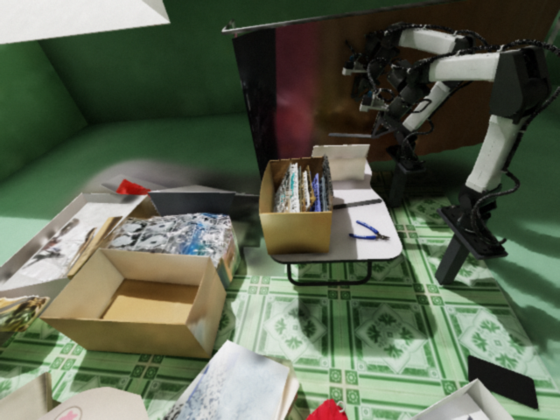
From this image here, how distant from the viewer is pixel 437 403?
0.606m

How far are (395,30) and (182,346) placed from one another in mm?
1218

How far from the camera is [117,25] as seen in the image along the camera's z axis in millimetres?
941

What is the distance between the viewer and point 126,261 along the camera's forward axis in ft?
3.157

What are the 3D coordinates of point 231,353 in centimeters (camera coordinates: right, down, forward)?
(-14.2, 42.1, 75.3)

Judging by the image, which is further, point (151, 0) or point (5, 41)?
point (5, 41)

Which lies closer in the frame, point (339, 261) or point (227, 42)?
point (339, 261)

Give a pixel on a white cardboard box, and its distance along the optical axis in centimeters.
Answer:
[493, 408], 60.8 centimeters

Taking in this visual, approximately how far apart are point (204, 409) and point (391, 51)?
1259 mm

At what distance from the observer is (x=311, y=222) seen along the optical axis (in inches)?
27.79

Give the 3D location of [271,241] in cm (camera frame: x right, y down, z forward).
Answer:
(-2.5, 9.5, 76.3)

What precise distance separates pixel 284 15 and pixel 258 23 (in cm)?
21.8

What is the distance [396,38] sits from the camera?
0.874 meters

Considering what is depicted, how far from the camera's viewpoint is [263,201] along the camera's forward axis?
804mm

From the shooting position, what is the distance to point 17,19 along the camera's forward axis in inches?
43.74

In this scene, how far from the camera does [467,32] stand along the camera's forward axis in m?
0.766

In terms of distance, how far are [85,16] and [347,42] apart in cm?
102.7

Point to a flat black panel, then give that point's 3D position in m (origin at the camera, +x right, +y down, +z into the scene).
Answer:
(511, 385), at (0.622, 0.472, 0.692)

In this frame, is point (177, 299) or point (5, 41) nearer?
point (177, 299)
